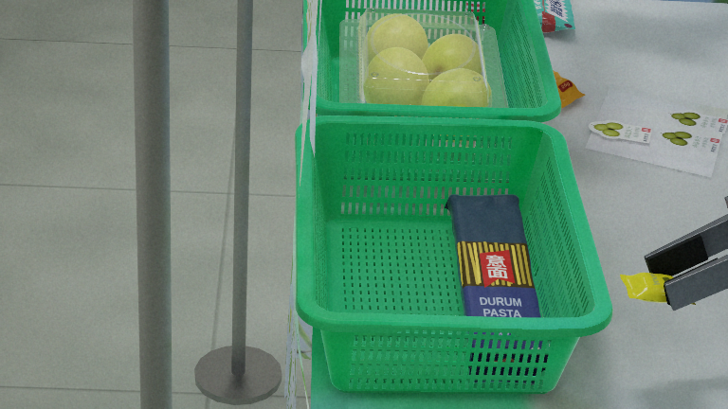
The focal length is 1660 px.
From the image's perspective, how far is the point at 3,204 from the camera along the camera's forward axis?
304.2cm

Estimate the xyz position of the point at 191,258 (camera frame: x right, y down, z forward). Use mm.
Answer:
(-306, 96, 2928)

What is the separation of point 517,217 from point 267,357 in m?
1.114

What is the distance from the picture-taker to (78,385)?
2611 millimetres

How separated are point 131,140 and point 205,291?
0.534 meters

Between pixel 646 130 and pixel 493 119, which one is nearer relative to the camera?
pixel 493 119

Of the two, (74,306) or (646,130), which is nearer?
(646,130)

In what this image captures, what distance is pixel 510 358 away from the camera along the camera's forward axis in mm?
1426

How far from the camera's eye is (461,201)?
5.428ft

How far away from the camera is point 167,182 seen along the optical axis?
1.042 metres

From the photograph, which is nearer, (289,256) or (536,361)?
(536,361)

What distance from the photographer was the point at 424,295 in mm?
1581

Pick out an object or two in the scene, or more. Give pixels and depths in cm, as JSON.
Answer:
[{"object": "green basket", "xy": [549, 240], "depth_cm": 158.2}, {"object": "small yellow packet", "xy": [640, 289], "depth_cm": 143.1}, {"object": "blue pasta packet", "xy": [501, 267], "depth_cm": 155.9}, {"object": "white sticker sheet", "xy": [690, 150], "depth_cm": 185.4}, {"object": "leaf print curtain", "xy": [308, 59], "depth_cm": 147.7}]

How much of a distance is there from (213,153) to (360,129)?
1.611 metres

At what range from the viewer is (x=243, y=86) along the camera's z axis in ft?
7.735

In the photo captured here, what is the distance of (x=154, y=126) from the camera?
1015 millimetres

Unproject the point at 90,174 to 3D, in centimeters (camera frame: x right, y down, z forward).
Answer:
(-52.0, -5.7, 314.9)

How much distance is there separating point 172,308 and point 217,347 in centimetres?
13.4
